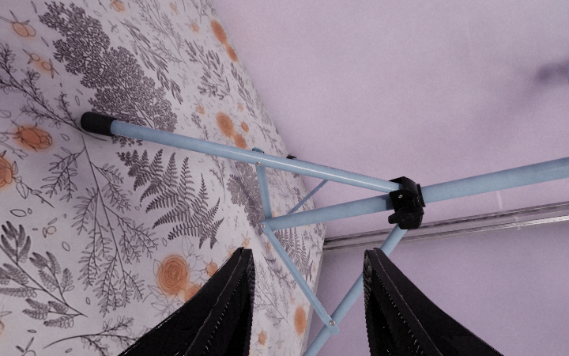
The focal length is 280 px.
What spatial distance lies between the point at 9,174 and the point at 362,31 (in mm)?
478

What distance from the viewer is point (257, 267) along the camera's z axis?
16.86 inches

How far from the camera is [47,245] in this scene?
21.2 cm

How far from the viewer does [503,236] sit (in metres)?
0.571

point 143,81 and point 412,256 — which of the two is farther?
point 412,256

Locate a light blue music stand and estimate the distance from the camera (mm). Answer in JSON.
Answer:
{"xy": [403, 193], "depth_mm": 287}

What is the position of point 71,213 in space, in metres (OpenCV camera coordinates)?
(-0.174, 0.029, 0.231)

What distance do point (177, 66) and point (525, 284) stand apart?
0.666 m

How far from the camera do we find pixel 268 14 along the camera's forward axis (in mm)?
482

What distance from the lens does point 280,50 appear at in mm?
510

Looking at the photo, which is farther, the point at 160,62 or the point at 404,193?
the point at 160,62

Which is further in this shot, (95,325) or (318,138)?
(318,138)

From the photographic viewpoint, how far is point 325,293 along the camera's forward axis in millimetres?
645

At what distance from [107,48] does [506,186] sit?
1.393ft

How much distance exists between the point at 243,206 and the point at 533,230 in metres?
0.580

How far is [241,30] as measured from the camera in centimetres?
50.8

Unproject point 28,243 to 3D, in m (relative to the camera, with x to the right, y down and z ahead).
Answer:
(-0.184, 0.047, 0.203)

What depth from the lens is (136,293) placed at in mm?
261
